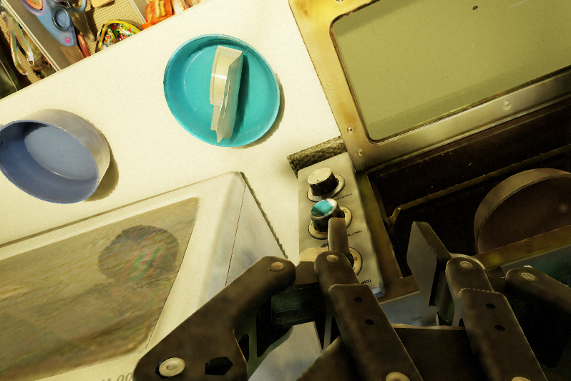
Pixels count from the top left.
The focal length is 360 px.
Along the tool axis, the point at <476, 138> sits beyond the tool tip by 0.248 m.
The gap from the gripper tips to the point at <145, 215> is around 0.351 m.
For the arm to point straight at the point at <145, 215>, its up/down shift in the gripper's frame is 0.090 m down.
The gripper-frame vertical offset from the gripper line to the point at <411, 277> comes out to 0.079 m down.
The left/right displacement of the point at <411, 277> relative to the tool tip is 0.047 m to the right.
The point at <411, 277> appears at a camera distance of 0.285 m.
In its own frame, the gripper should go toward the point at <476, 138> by 0.152 m to the right and 0.000 m up.
